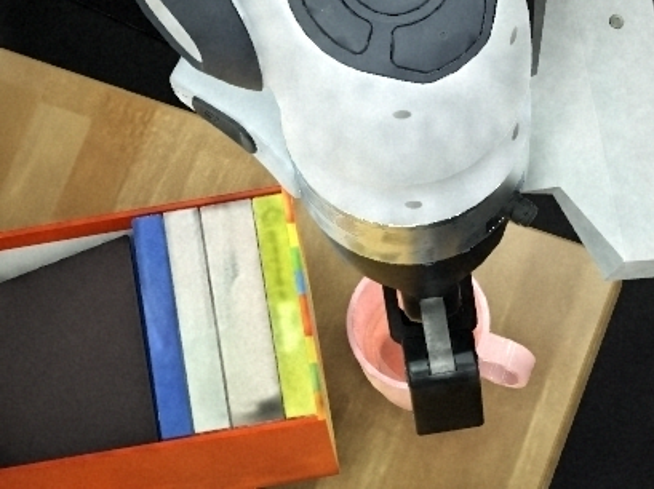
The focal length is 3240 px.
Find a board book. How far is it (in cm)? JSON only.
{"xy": [219, 230], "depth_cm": 138.6}
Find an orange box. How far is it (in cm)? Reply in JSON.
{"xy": [199, 459], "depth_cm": 138.3}
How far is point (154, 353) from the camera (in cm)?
137.0
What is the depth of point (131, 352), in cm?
139.7
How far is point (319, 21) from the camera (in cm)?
101.0
